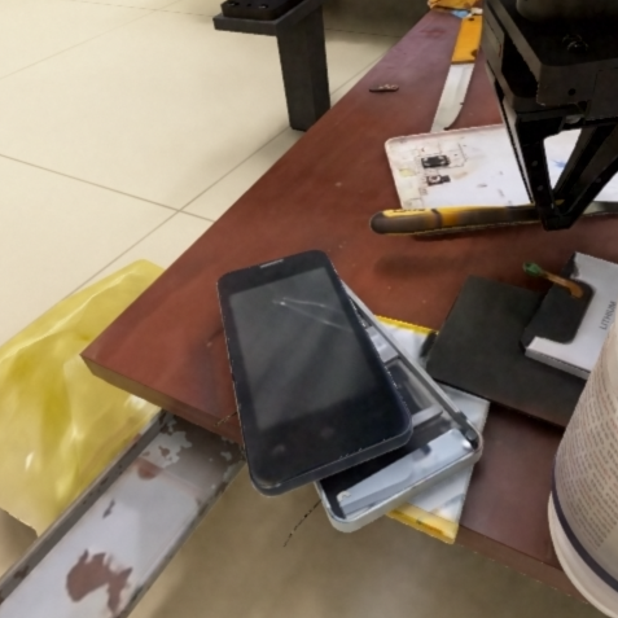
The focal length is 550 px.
[request] Roughly how much farther back than the black phone located at [289, 355] is the point at [115, 128]?
[reply] 0.576 metres
[request] Roughly how much farther back than the point at [254, 296] is the point at [66, 35]?
[reply] 0.903 metres
[request] Roughly how much farther back than the point at [518, 485] is the point at [410, 204]?
[reply] 0.128 metres
[request] Roughly how much farther back than the point at [451, 92] is the point at [84, 18]?
[reply] 0.820 metres
[request] Compute the norm of the vector from the black phone located at [289, 355] to the point at [254, 296].
[reply] 0.042 metres
